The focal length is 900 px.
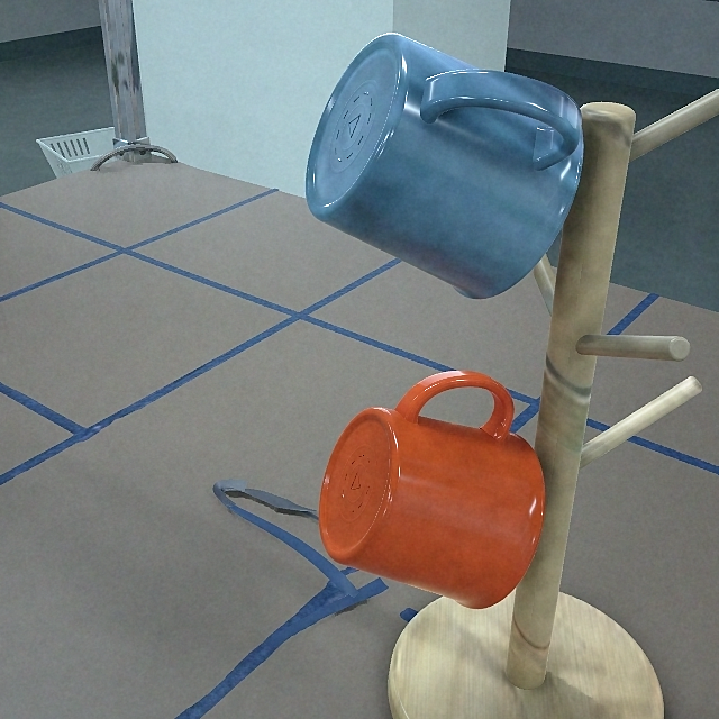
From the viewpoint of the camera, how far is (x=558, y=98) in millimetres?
263

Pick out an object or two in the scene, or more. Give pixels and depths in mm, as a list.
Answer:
- orange cup [482, 530]: 348 mm

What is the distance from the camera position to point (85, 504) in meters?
0.580

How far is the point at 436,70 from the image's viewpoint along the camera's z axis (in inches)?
10.93

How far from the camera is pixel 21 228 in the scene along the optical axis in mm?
987

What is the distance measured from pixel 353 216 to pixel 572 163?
0.239 feet

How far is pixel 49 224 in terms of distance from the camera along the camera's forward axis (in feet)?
3.279

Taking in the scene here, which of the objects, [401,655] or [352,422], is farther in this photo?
[401,655]

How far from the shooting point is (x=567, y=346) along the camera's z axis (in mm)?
346

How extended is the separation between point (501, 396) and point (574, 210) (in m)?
0.085

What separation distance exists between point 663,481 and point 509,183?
38.5 centimetres

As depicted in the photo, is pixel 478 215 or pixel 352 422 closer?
pixel 478 215

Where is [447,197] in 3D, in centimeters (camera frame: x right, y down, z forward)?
(2.7, -5.0, 28.1)

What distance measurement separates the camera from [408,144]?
0.271 meters

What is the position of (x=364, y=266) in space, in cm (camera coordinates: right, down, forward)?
(0.5, -9.3, 90.8)

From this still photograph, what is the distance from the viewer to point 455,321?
31.73 inches

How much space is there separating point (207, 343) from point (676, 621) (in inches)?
17.17

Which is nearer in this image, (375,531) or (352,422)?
(375,531)
